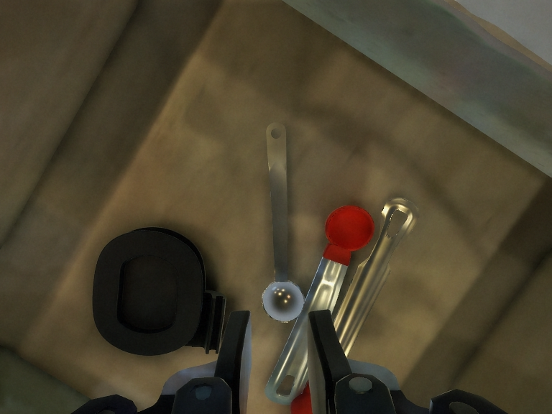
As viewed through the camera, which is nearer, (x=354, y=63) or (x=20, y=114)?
(x=20, y=114)

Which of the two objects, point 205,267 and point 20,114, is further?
point 205,267

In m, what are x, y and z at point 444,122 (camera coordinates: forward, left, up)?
(0.202, -0.085, 0.042)

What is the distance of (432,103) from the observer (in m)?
0.20

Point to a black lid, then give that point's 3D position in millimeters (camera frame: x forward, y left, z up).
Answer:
(159, 288), at (201, 58, -41)

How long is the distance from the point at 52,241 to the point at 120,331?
0.201ft

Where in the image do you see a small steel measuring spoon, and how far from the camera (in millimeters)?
(276, 295), 212 millimeters

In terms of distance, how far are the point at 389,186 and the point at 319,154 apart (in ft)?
0.13

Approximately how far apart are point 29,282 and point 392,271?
19.3 cm

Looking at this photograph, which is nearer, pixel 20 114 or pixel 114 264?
pixel 20 114

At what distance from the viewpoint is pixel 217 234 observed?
21.0 cm

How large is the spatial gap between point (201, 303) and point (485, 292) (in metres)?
0.15

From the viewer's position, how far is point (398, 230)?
0.682ft

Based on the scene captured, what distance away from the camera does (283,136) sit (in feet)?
0.66

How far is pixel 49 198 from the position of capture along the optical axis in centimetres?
21.0

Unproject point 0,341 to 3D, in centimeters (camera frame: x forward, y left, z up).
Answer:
(21.9, 15.0, -7.3)

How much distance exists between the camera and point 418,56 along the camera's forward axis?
0.07 meters

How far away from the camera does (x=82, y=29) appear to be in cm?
17.1

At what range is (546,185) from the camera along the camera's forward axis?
20.4 cm
